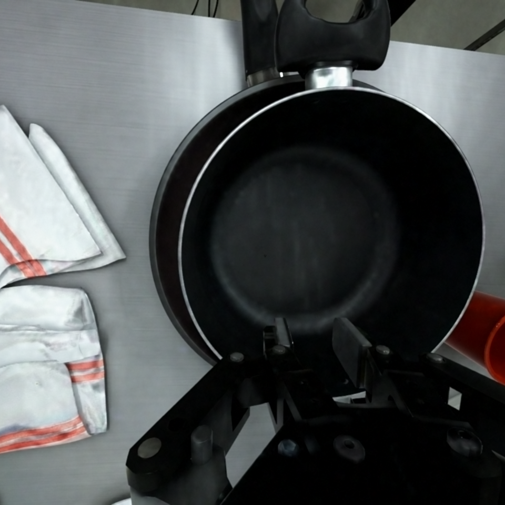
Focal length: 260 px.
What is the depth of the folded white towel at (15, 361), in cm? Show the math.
Actual size ~ 18.7 cm
Edge pixels: (7, 287), (26, 449)
Apparent size = sqrt((26 - 7)**2 + (449 - 287)**2) = 163 px
Distance from the camera = focal length * actual size / apparent size = 260 * 18.7 / 163 = 29.8 cm
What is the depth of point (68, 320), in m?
0.272
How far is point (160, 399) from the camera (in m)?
0.330
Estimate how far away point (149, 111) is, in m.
0.276
